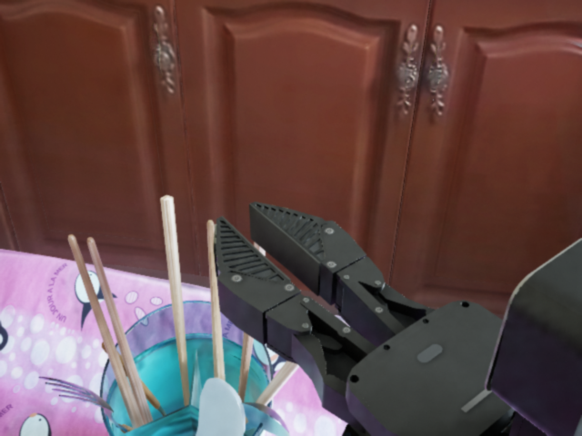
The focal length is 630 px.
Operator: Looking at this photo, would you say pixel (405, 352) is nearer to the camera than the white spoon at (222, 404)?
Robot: yes
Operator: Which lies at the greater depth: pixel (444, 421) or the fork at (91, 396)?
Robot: fork at (91, 396)
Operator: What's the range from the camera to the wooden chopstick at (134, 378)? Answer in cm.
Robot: 46.9
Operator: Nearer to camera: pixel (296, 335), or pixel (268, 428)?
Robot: pixel (296, 335)
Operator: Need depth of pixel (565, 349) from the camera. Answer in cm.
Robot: 15.8
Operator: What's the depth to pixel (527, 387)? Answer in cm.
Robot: 17.4
